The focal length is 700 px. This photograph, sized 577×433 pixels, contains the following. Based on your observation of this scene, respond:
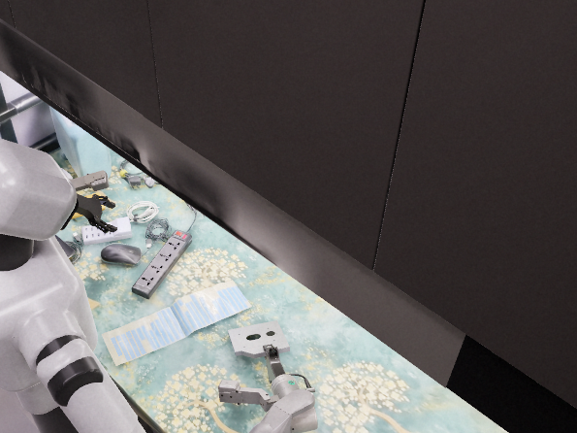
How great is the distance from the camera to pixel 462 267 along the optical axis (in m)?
0.857

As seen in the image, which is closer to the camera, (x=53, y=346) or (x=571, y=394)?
(x=571, y=394)

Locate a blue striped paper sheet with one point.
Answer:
(162, 333)

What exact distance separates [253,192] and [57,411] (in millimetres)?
707

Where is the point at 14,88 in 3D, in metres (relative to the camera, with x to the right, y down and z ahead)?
(-0.796, -0.370, 1.997)

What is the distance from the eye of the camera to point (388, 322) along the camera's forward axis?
104.4 centimetres

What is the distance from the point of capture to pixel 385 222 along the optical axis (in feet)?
2.992

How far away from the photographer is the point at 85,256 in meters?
1.896

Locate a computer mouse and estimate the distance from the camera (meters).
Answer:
(112,255), 1.867 meters

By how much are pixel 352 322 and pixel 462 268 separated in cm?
94.5

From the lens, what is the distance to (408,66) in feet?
2.453

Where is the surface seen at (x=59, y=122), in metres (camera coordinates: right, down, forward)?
(-0.661, -0.270, 1.994)

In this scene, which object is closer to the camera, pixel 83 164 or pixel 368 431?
pixel 368 431

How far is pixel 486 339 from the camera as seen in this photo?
35.35 inches

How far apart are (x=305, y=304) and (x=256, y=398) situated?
394 millimetres

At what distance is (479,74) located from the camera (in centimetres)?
69.2

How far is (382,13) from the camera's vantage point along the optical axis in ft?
2.406

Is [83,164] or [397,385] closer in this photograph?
[397,385]

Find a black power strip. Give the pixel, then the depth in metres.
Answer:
(157, 274), 1.829 metres

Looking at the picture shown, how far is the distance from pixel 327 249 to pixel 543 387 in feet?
1.142
